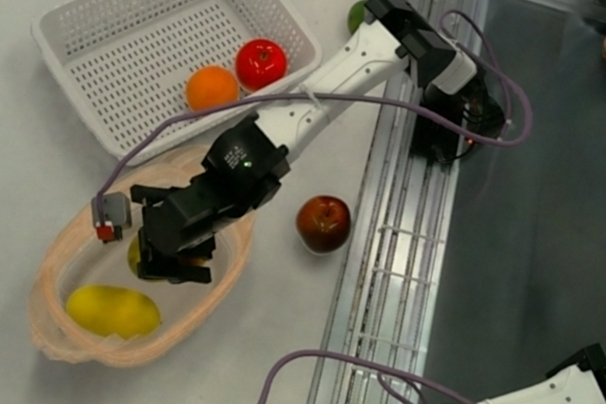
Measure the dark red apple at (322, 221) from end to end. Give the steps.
True size ≈ 7.9 cm
Edges: (311, 197), (337, 250)
Apparent size = sqrt((337 - 311)^2 + (250 - 197)^2) = 59 px
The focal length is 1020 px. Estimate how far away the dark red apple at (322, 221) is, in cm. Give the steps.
Distance = focal length * true size / apparent size = 1020 * 7.9 / 59 = 136.6 cm
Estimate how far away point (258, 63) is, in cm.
145.4
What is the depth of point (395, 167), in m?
1.536
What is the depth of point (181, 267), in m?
1.247
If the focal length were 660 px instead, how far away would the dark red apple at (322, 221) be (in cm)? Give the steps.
Distance = focal length * true size / apparent size = 660 * 7.9 / 59 = 88.4 cm
